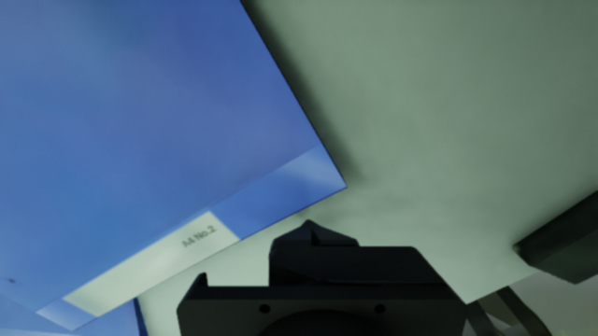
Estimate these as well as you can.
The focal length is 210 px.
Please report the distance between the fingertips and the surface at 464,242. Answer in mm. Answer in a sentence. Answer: The separation between the fingertips and the surface at 464,242 measures 156 mm.
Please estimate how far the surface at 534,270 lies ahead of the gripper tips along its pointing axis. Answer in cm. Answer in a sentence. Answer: The approach depth from the fingertips to the surface at 534,270 is about 2.9 cm.
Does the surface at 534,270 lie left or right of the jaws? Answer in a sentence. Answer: Measured against the claw, the surface at 534,270 lies right.
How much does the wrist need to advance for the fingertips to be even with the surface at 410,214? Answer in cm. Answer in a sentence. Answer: The forward offset of the surface at 410,214 from the gripper's fingertips along the approach axis is 0.6 cm.
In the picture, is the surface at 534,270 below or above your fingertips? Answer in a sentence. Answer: In the picture, the surface at 534,270 is below the fingertips.
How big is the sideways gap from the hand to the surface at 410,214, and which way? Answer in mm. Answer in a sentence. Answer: The left/right displacement of the surface at 410,214 relative to the tool tip is 90 mm right.
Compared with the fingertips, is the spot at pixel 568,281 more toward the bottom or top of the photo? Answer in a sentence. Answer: The spot at pixel 568,281 is nearer the bottom of the photo than the fingertips.
